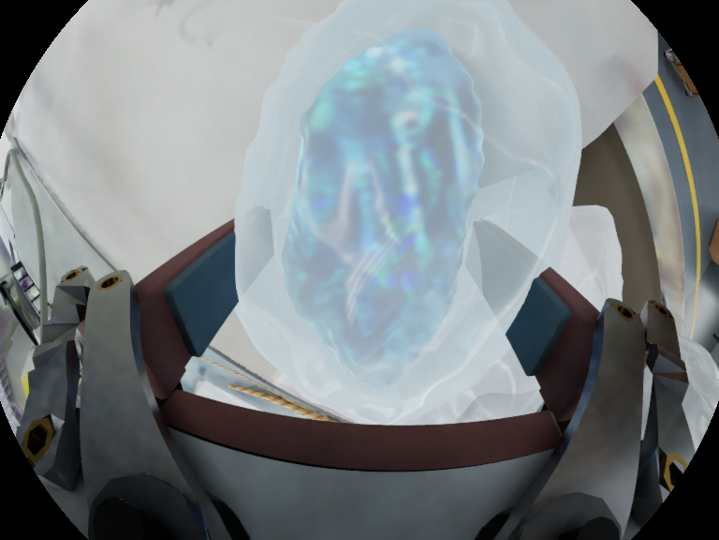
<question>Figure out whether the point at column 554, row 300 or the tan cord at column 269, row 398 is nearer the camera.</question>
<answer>the point at column 554, row 300</answer>
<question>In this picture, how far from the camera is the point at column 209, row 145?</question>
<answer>4.0 inches</answer>
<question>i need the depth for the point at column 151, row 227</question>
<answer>4.8 inches</answer>
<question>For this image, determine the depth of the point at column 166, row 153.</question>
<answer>4.0 inches</answer>
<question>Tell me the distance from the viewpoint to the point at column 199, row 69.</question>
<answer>3.3 inches</answer>
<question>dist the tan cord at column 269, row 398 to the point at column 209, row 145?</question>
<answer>6.7 inches</answer>
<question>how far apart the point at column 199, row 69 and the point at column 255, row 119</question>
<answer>1.7 inches</answer>
